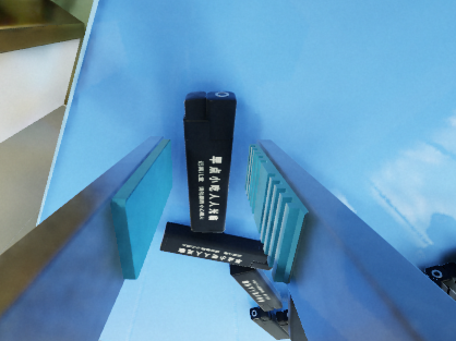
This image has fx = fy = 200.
### how to center the jaws on the spot at (362, 187)? left or right, up or down, how much
[A] left by 83 millimeters and down by 21 millimeters
[B] right by 83 millimeters and up by 21 millimeters
[C] left by 83 millimeters and up by 21 millimeters
[D] right by 83 millimeters and down by 21 millimeters
D

### How far does the TCP still need to travel forward to reach the level of the spot at (155, 114), in mm?
10 millimeters.

### left/right + up/down from the tool axis to the spot at (155, 114)
[A] left by 24 millimeters and up by 19 millimeters
[B] right by 24 millimeters and up by 19 millimeters
A

### tcp to the spot at (362, 187) along the approach axis, how far
(in mm)
20 millimeters.

